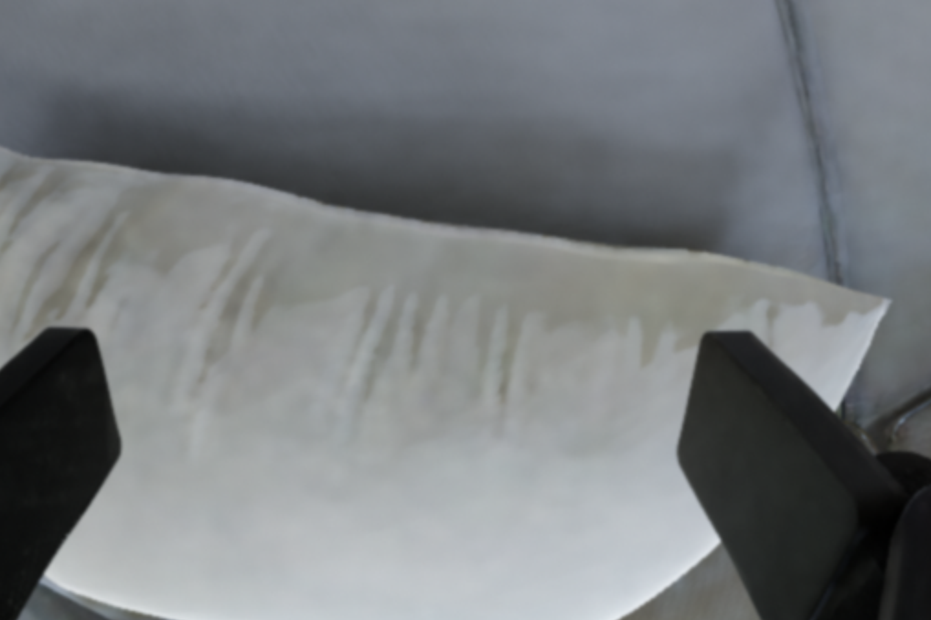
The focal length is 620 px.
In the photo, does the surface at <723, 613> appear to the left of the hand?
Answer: nope
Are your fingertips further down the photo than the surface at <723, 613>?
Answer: nope
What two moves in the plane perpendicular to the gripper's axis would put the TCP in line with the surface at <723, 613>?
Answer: right 21.5 cm, down 30.4 cm
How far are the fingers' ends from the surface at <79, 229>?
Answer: 15.2 cm
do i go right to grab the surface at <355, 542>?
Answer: nope
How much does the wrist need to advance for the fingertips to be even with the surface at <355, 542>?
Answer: 7.4 cm
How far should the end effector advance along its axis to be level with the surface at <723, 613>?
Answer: 16.7 cm
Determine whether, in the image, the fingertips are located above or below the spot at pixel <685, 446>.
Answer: above
